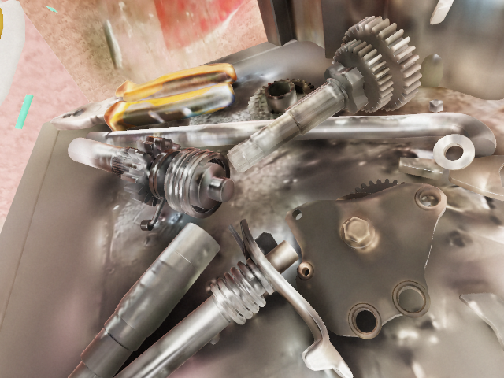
Estimate depth: the kick start shaft at (146, 171). (in cm) Number only.
=> 20.2
Can you estimate how wide the dark oil pump plate actually is? (in cm) Number only.
=> 5.6
camera to the steel gear shaft at (387, 61) distance pls
(in cm) Number only.
=> 19.2
Which is at less depth: the dark oil pump plate or the orange handled pliers?
=> dark oil pump plate
